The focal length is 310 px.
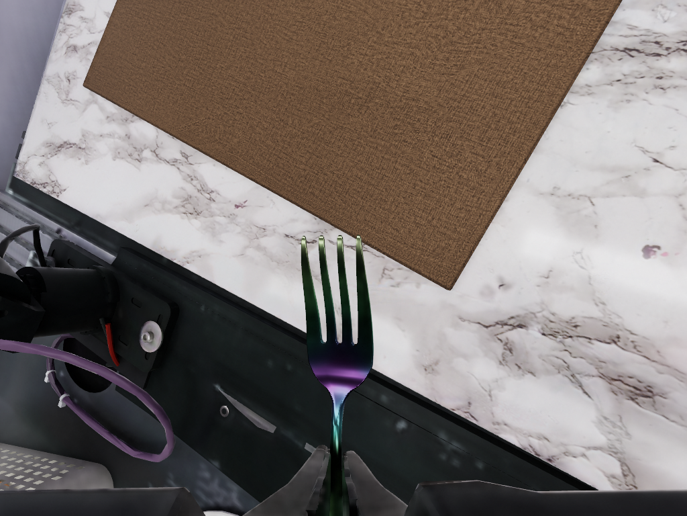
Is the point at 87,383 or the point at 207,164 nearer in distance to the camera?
the point at 207,164

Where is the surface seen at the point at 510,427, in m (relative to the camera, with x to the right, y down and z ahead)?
(0.106, 0.108, 0.200)

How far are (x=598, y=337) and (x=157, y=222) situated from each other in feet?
1.231

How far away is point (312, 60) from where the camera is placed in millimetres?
267

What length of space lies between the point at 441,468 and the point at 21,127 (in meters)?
0.655

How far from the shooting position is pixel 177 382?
0.297 m

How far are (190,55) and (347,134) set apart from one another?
7.88 inches

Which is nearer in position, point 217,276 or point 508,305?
point 508,305

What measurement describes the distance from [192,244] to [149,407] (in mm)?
143

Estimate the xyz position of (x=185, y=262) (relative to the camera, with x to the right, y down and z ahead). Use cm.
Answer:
(-15.2, 0.4, 30.4)

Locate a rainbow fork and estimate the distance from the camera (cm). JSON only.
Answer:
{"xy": [335, 356], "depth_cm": 12.0}

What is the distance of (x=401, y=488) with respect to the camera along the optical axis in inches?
8.69

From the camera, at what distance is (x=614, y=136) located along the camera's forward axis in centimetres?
19.1

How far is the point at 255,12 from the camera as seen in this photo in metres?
0.292

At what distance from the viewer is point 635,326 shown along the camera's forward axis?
18.2 cm

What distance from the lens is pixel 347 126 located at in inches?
9.91

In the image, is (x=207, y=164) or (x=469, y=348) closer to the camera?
(x=469, y=348)

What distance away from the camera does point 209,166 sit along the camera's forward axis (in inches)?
11.86
